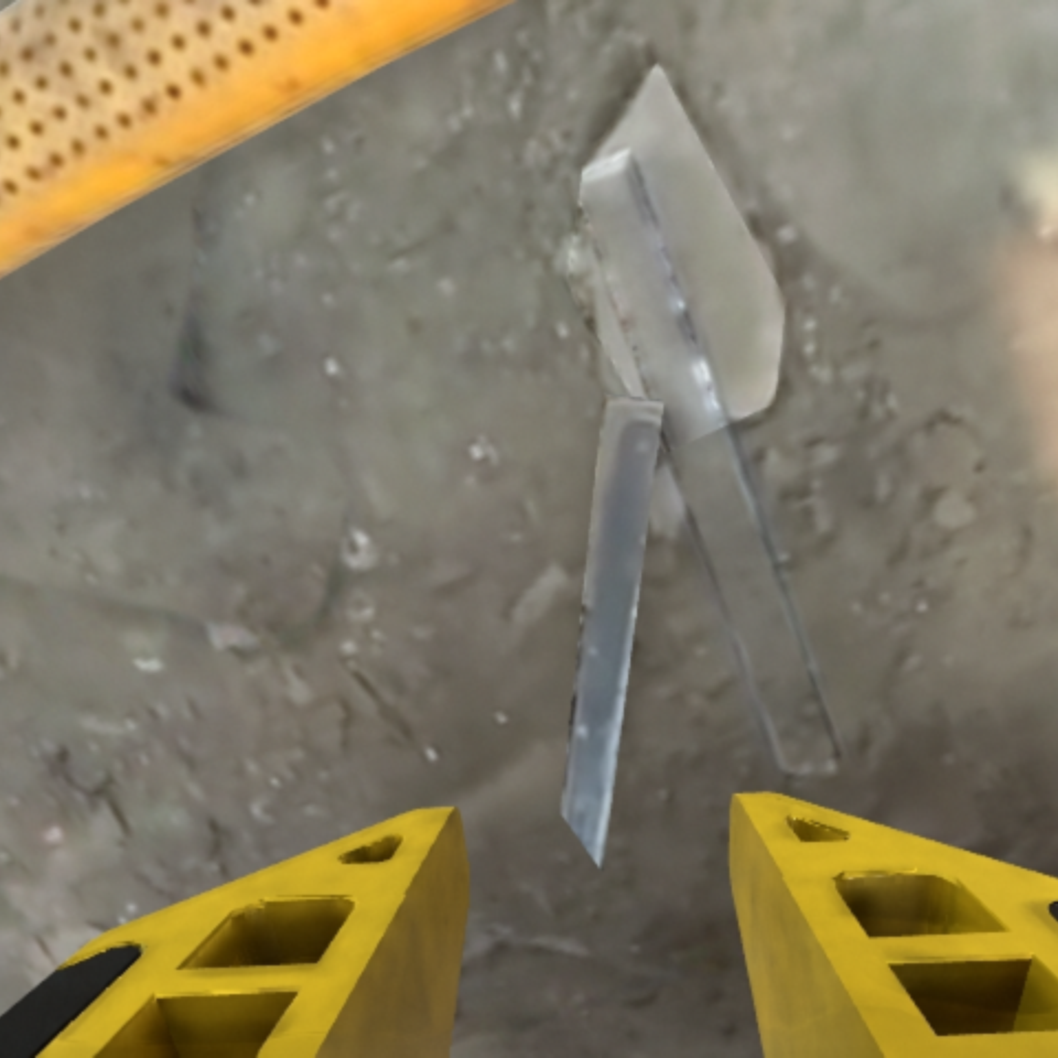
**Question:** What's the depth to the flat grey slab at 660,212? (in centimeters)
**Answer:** 13.6 cm

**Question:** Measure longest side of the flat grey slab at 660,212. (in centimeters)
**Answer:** 5.5 cm

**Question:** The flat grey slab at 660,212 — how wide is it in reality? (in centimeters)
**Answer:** 3.3 cm

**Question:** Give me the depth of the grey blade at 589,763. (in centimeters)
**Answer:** 17.1 cm

